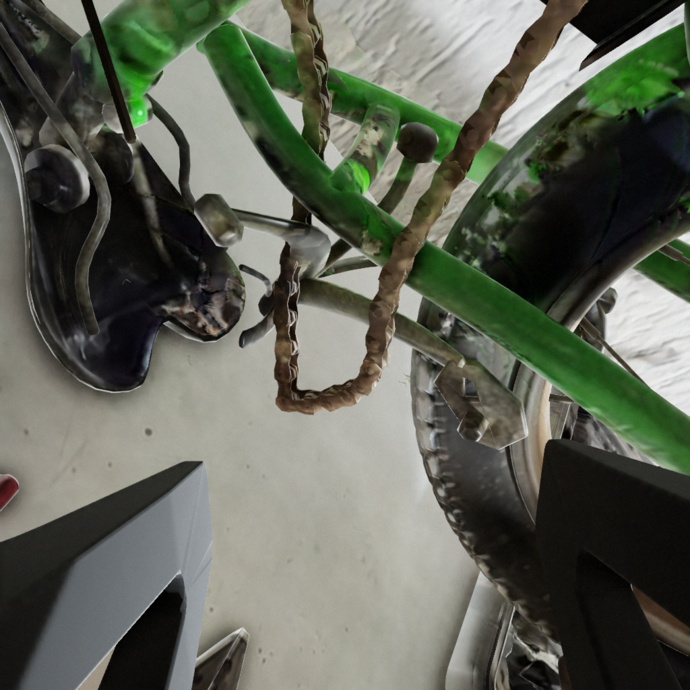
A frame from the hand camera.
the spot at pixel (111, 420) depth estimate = 12.9 inches.
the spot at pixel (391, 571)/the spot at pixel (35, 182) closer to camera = The spot at pixel (35, 182).
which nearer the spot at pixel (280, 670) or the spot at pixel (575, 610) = The spot at pixel (575, 610).
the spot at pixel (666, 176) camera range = 7.8 inches.
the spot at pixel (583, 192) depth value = 8.2 inches.
